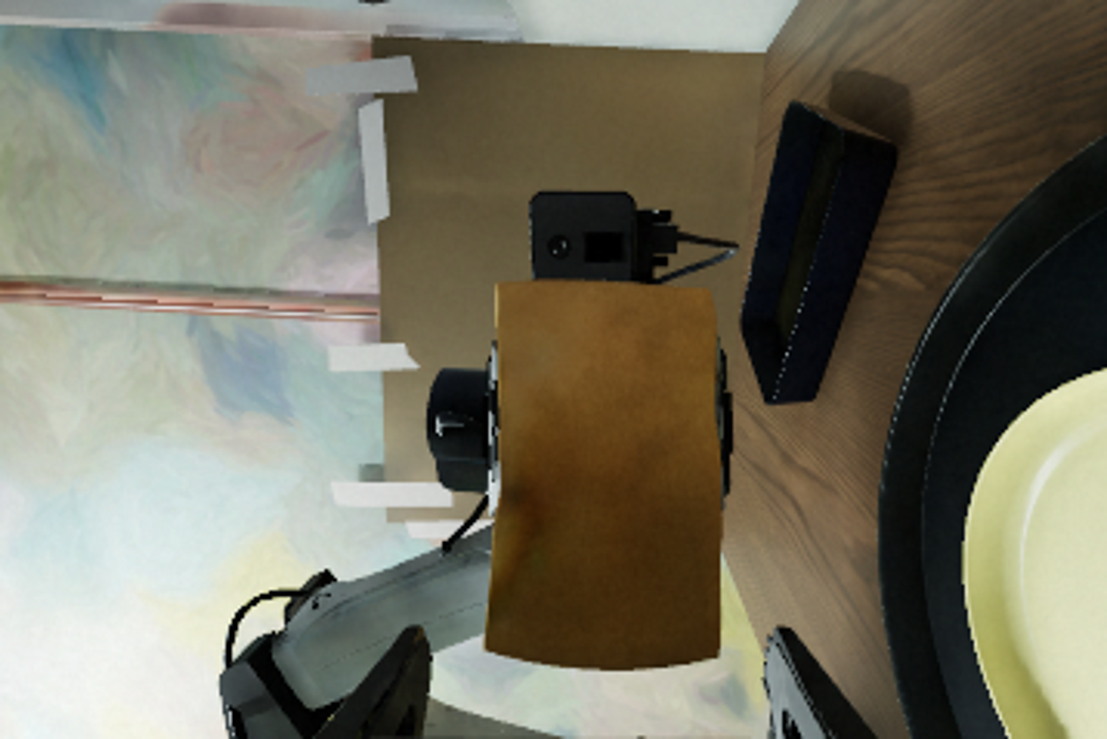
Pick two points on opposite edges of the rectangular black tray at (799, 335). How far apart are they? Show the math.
Real span ≈ 27.6 cm
Edges: (758, 386), (847, 119)
Span in pixels = √((847 − 758)² + (386 − 119)²) = 281 px
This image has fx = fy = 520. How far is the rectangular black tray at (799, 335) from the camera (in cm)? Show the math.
Depth = focal length × real span ÷ span in pixels = 520 × 27.6 ÷ 281 = 51.1 cm
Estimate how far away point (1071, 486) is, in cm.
22.7
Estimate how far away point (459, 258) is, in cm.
87.2
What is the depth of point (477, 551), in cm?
32.0
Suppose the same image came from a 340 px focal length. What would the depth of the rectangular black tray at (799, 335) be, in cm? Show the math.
Depth = focal length × real span ÷ span in pixels = 340 × 27.6 ÷ 281 = 33.4 cm
